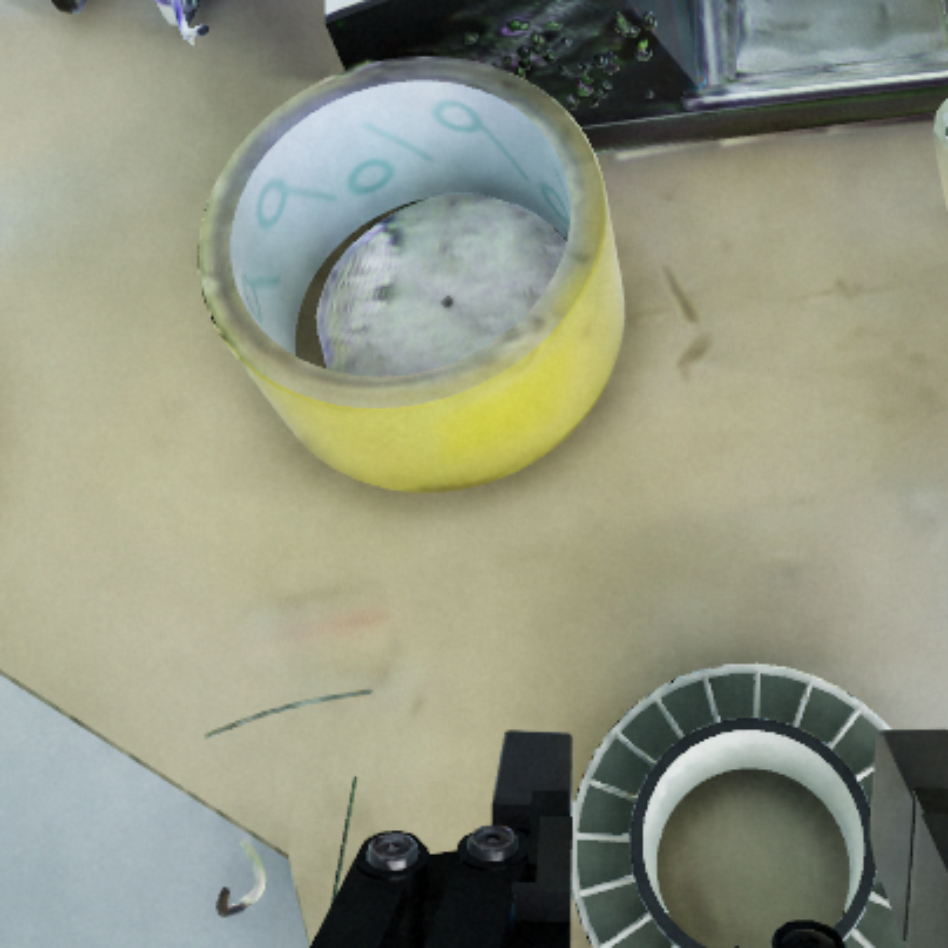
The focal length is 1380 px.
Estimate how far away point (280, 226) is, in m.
0.323
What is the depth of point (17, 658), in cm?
31.2
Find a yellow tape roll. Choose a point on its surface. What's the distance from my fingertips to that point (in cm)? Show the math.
Where the fingertips would meet: at (722, 788), depth ≈ 16.7 cm
Yellow tape roll: at (461, 423), depth ≈ 28.5 cm
Ahead = object depth - fingertip depth = 28.5 - 16.7 = 11.8 cm
Right of the fingertips ≈ -4.3 cm
Down from the fingertips ≈ -4.1 cm
Distance = √(ahead² + right² + down²) = √(11.8² + (-4.3)² + (-4.1)²) = 13.2 cm
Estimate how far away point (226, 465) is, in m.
0.327
